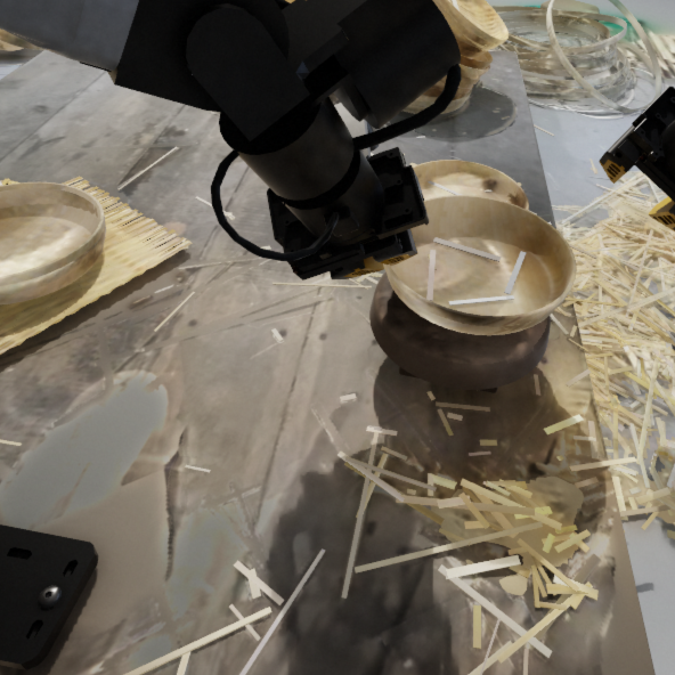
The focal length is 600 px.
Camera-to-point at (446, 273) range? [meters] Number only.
0.486
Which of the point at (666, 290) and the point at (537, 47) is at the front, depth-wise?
point at (666, 290)
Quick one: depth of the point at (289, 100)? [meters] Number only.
0.263
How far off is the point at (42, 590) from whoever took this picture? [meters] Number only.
0.411
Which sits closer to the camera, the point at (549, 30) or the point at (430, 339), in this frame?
point at (430, 339)
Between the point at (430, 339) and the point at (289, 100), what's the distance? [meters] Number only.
0.247
